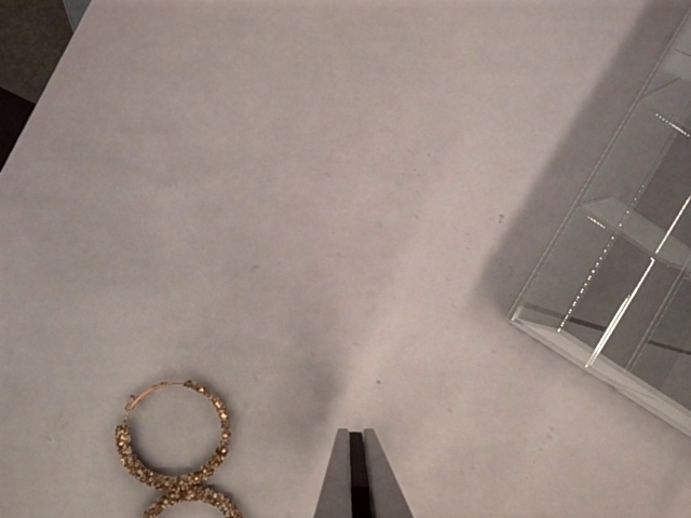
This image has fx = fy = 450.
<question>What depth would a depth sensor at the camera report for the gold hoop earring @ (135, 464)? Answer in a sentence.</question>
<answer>Looking through the camera, the gold hoop earring @ (135, 464) is about 18.2 cm away.</answer>
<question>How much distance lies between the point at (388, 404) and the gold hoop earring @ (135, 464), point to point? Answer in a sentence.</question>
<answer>The real-world distance between the point at (388, 404) and the gold hoop earring @ (135, 464) is approximately 10.7 cm.</answer>
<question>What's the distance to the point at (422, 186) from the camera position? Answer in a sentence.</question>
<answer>In this image, the depth of the point at (422, 186) is roughly 20.0 cm.</answer>
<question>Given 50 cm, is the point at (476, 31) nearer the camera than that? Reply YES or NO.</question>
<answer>YES</answer>
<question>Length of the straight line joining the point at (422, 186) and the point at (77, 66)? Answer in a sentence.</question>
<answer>Going straight from the point at (422, 186) to the point at (77, 66) covers 15.5 cm.</answer>
